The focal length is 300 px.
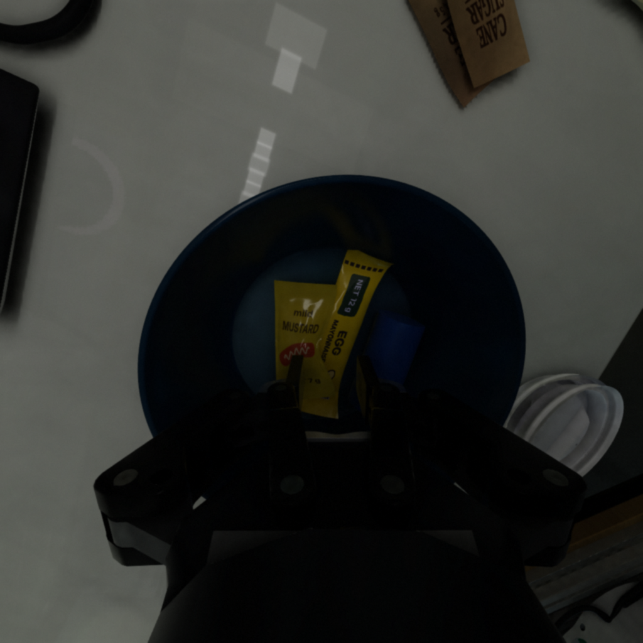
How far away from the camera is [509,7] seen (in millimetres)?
155

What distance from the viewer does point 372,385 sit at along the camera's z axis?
5.52 inches

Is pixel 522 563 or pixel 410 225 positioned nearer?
pixel 522 563

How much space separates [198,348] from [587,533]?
2.183 feet

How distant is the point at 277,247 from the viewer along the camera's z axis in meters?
0.159

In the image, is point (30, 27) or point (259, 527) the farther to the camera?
point (30, 27)

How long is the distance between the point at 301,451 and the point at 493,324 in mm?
118

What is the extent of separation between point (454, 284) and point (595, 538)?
60.3 centimetres

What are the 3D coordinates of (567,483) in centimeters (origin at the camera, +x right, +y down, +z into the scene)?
(6.7, 4.4, 8.2)

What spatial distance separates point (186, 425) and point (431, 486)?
8.1 cm

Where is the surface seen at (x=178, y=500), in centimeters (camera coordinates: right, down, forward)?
(-3.9, 4.9, 8.4)

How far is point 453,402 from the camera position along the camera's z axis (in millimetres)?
121

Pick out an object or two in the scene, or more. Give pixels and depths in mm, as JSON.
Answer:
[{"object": "sugar packet", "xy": [503, 50], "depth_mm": 159}, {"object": "yellow packets", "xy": [332, 344], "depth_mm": 191}, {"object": "black power cord", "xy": [32, 34], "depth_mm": 132}]

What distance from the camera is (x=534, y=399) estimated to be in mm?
237

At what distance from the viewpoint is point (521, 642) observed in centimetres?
3.6

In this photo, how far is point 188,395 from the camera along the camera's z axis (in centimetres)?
15.2

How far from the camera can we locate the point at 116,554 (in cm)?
8.6

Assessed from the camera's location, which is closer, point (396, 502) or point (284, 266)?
point (396, 502)
